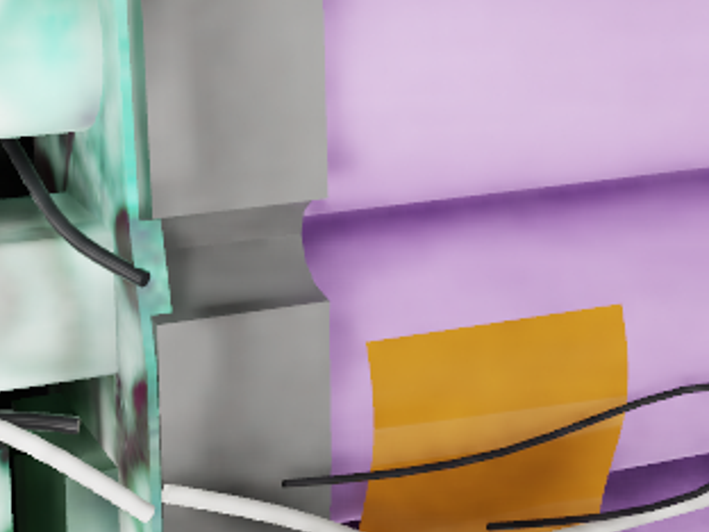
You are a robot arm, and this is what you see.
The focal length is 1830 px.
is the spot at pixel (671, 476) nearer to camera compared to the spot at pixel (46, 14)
nope
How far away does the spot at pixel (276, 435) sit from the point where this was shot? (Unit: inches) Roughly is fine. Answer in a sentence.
Measured from the camera, the spot at pixel (276, 435) is 4 inches away.
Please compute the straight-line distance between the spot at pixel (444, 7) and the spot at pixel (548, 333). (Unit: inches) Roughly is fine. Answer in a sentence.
Measured in 3D, the distance from the spot at pixel (444, 7) to the spot at pixel (548, 333) is 1 inch.
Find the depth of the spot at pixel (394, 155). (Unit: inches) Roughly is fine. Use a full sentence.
The distance from the camera to the spot at pixel (394, 155) comes out to 5 inches.
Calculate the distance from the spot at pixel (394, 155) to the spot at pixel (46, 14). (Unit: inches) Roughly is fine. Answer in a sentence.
Measured point to point, the spot at pixel (394, 155) and the spot at pixel (46, 14) are 1 inch apart.
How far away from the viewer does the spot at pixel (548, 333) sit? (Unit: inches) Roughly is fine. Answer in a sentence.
The distance between the lens and the spot at pixel (548, 333) is 5 inches.
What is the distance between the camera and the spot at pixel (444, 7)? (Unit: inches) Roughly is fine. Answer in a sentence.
Seen from the camera, the spot at pixel (444, 7) lies at a depth of 4 inches.
